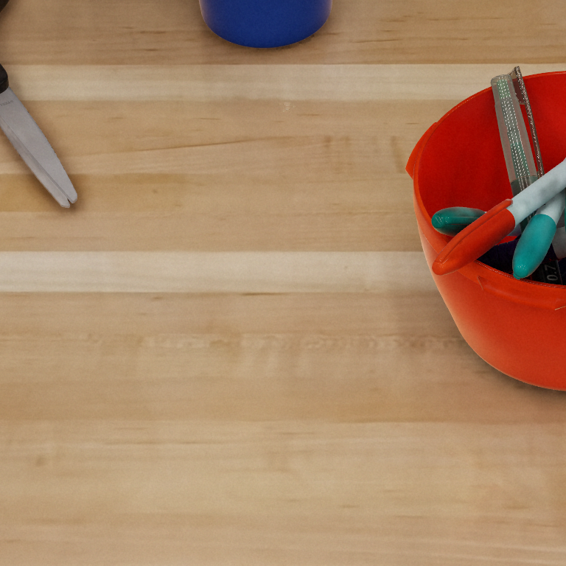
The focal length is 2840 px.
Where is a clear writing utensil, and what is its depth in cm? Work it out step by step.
Position in the image: (509, 101)
Edges: (499, 134), (535, 127)
Span in the image = √((535 − 499)² + (134 − 127)²) = 37 px
Actual span ≈ 1.6 cm
Depth = focal length × actual span ÷ span in the image = 2840 × 1.6 ÷ 37 = 122.8 cm
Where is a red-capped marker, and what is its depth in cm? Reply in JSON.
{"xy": [542, 195], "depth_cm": 116.7}
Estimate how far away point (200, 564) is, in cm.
113.4
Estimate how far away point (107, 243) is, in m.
1.273
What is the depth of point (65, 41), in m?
1.379
